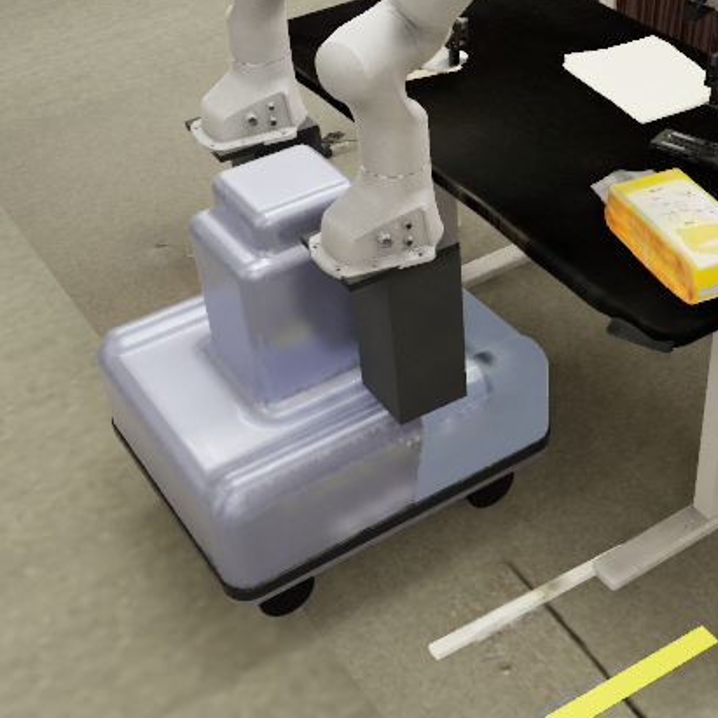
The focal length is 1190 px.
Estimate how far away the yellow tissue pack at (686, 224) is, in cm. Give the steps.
Physical size ≈ 15.2 cm
Opposite edges: (646, 265), (714, 197)
Apparent size = √((714 - 646)² + (265 - 197)²) = 96 px
Depth = focal length · physical size / apparent size = 1190 · 15.2 / 96 = 188.4 cm
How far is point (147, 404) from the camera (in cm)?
222.4
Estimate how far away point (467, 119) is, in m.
2.284
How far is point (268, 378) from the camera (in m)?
2.141
